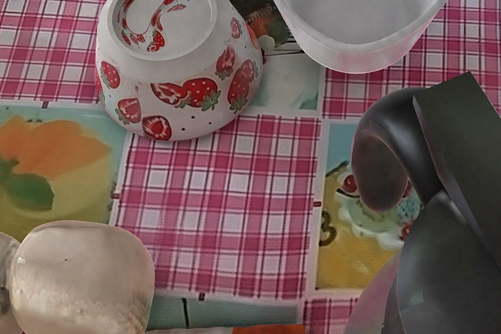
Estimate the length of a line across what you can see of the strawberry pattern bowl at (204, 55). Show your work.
Actual size ~ 10.9 cm
Edge pixels: (95, 55), (262, 55)
Size in pixels = 262 - 95 = 167 px
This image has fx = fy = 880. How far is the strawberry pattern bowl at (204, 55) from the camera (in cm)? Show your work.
Depth = focal length * actual size / size in pixels = 880 * 10.9 / 167 = 57.4 cm
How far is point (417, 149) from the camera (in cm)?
30.6
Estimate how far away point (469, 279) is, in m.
0.258
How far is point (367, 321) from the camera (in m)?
0.331
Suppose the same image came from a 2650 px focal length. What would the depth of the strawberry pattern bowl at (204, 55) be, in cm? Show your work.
Depth = focal length * actual size / size in pixels = 2650 * 10.9 / 167 = 173.0 cm
